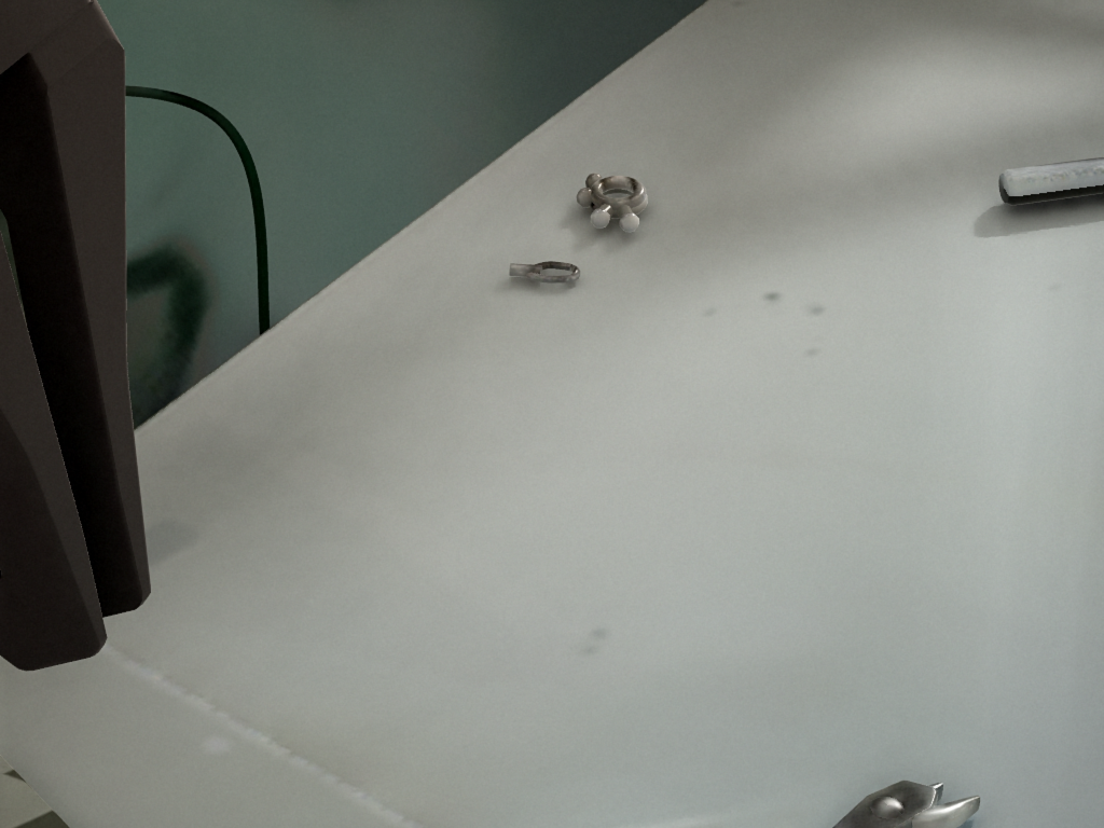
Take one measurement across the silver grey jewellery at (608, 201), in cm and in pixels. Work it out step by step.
Actual span ≈ 1.3 cm
Edges: (576, 197), (645, 206)
Span in pixels = √((645 − 576)² + (206 − 197)²) = 70 px
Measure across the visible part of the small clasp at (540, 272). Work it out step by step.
Actual span ≈ 1.3 cm
Edges: (508, 272), (579, 272)
Span in pixels = 579 − 508 = 71 px
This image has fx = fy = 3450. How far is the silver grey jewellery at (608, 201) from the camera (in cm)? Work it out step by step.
Depth = focal length × actual span ÷ span in pixels = 3450 × 1.3 ÷ 70 = 64.1 cm
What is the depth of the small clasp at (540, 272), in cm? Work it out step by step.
Depth = focal length × actual span ÷ span in pixels = 3450 × 1.3 ÷ 71 = 63.2 cm
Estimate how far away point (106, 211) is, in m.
0.44
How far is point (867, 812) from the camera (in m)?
0.48
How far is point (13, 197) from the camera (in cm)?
43.2
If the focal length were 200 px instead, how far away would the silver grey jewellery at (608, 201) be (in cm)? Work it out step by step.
Depth = focal length × actual span ÷ span in pixels = 200 × 1.3 ÷ 70 = 3.7 cm
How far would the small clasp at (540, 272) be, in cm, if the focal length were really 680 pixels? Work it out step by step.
Depth = focal length × actual span ÷ span in pixels = 680 × 1.3 ÷ 71 = 12.5 cm
